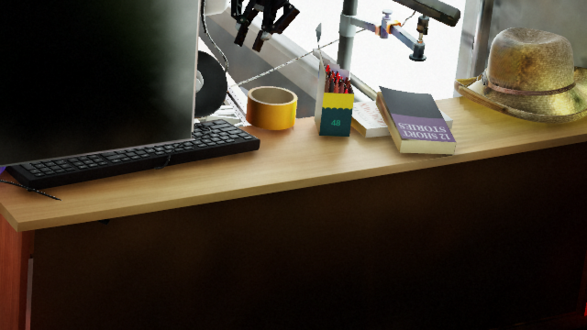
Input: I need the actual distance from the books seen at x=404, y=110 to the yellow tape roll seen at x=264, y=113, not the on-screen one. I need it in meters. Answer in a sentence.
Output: Measured point to point, the books seen at x=404, y=110 and the yellow tape roll seen at x=264, y=113 are 0.26 metres apart.
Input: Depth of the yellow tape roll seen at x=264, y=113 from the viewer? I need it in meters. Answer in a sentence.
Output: The camera sees the yellow tape roll seen at x=264, y=113 at a depth of 3.55 metres.
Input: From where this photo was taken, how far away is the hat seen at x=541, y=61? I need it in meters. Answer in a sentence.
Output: Relative to the camera, the hat seen at x=541, y=61 sits at a depth of 3.73 metres.
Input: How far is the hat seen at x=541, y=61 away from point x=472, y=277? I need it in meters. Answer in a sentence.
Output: Between the hat seen at x=541, y=61 and point x=472, y=277, the distance is 0.43 metres.
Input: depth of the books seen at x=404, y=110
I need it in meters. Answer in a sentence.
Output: Relative to the camera, the books seen at x=404, y=110 sit at a depth of 3.59 metres.
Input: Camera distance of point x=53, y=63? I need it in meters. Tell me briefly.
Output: The distance between the lens and point x=53, y=63 is 3.03 metres.
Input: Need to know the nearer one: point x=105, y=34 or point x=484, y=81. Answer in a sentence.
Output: Between point x=105, y=34 and point x=484, y=81, the one that comes first in depth is point x=105, y=34.
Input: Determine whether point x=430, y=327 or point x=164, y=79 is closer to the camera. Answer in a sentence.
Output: In this photo, of point x=430, y=327 and point x=164, y=79, the one closer to the camera is point x=164, y=79.
